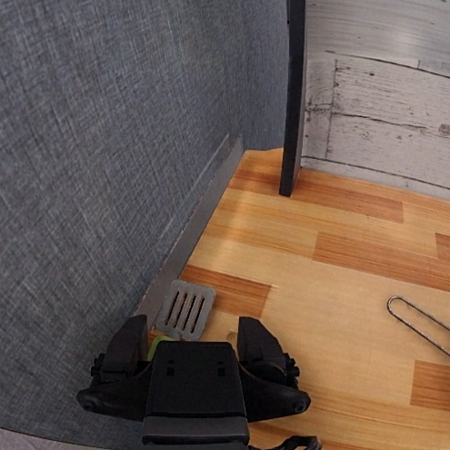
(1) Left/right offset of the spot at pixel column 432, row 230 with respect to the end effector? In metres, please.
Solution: right: 0.207 metres
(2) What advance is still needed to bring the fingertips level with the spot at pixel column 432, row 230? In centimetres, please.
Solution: 5.6 centimetres
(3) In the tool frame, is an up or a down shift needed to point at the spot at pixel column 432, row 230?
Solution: up
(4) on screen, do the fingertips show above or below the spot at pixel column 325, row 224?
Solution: below
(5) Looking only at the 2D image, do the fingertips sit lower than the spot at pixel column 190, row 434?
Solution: no
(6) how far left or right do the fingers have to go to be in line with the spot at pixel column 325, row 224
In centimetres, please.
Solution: right: 10.9 centimetres
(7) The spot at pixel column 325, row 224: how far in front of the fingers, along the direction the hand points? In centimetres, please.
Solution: 8.1 centimetres
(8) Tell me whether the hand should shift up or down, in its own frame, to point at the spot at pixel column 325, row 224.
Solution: up
